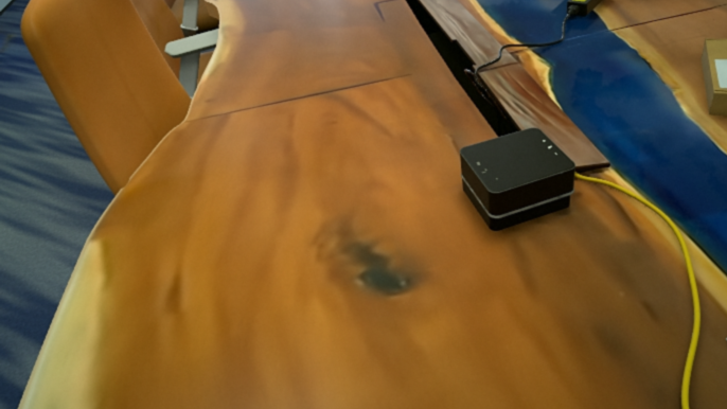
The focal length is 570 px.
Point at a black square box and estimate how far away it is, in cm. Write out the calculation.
Location: (501, 167)
Endpoints: (466, 194), (571, 159)
Apparent size = √((571 − 466)² + (194 − 159)²) = 111 px
Real size ≈ 15.6 cm
Distance = focal length × real size ÷ apparent size = 570 × 15.6 ÷ 111 = 80.1 cm
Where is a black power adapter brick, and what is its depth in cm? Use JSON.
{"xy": [582, 3], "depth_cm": 130.8}
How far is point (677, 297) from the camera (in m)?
0.666
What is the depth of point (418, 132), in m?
1.015
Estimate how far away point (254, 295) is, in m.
0.749
